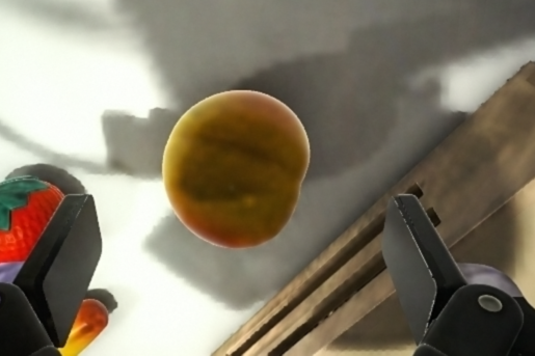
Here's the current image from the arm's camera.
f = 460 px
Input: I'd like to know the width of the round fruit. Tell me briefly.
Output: The round fruit has a width of 51 mm.
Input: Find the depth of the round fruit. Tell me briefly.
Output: The round fruit is at a depth of 155 mm.
